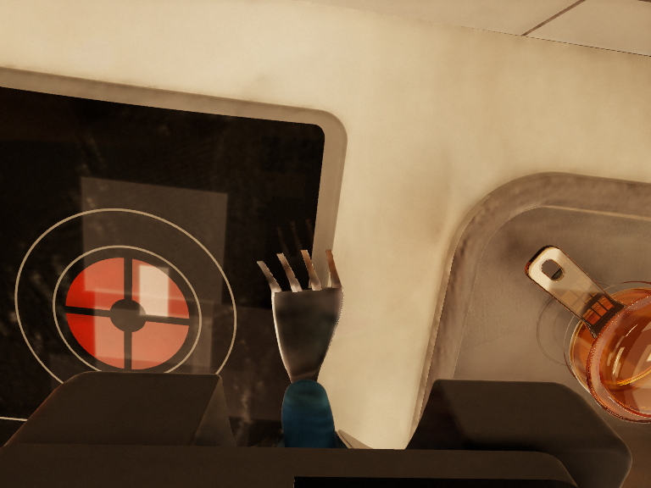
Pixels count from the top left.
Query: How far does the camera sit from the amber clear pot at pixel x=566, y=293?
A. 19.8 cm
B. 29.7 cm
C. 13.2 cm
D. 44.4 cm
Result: A.
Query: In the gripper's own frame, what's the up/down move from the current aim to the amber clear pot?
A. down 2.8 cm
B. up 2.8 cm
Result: B.
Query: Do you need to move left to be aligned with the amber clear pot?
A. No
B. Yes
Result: A.
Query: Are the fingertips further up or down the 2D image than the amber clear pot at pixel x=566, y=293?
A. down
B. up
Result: A.
